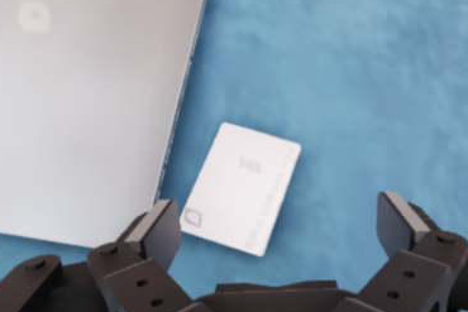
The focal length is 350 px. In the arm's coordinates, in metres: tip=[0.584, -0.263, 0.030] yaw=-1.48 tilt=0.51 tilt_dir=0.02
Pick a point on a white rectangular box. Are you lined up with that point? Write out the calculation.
White rectangular box: pixel (225, 212)
Where the gripper would land: (275, 217)
Gap right in the image ≈ -0.031 m
Gap up in the image ≈ 0.004 m
Image right, in the arm's axes = (cos(yaw), sin(yaw)) = (cos(-1.48), sin(-1.48)) = (0.091, -0.996)
Image up, in the arm's axes = (-sin(yaw), cos(yaw)) = (0.996, 0.091)
Move = gap right * image right + gap up * image up = -0.031 * (0.091, -0.996) + 0.004 * (0.996, 0.091) = (0.001, 0.031) m
Goal = tip + move = (0.584, -0.263) + (0.001, 0.031) = (0.585, -0.232) m
Distance to move = sqrt(0.001^2 + 0.031^2) = 0.031 m
Lined up (within 0.02 m)? 0.031 >= 0.02, so no
